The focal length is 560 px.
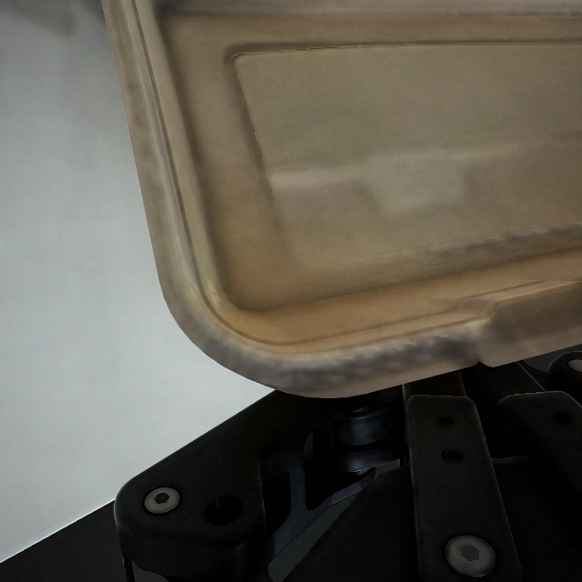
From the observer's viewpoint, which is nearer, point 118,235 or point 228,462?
point 228,462

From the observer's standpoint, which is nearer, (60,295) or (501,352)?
(501,352)

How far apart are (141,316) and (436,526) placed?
13.9 cm

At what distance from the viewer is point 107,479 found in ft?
0.607

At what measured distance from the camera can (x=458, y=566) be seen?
2.59 inches

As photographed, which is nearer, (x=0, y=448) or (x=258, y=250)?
(x=258, y=250)

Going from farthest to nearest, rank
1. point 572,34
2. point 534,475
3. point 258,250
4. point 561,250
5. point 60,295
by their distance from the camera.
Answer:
point 572,34 > point 60,295 > point 561,250 > point 258,250 > point 534,475

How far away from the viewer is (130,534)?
8.1 centimetres

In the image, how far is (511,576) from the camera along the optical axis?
0.065m

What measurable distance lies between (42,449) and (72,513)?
0.076ft

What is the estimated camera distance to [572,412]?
0.093 metres

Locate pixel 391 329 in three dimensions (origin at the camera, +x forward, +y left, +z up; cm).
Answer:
(10.7, -1.9, -0.7)

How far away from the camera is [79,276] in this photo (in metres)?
0.185

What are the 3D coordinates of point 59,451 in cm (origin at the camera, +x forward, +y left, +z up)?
(18.1, 7.5, -5.2)

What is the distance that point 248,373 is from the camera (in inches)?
3.67

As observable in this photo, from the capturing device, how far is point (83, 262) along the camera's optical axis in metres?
0.185

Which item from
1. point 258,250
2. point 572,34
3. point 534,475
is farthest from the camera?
point 572,34

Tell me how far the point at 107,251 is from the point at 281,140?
7.4 centimetres

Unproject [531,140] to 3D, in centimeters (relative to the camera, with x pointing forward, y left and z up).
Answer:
(17.5, -7.5, 4.7)

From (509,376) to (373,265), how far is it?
1.81 inches

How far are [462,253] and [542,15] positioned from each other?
12.0cm

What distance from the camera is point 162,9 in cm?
16.5

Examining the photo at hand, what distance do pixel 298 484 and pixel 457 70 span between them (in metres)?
0.141
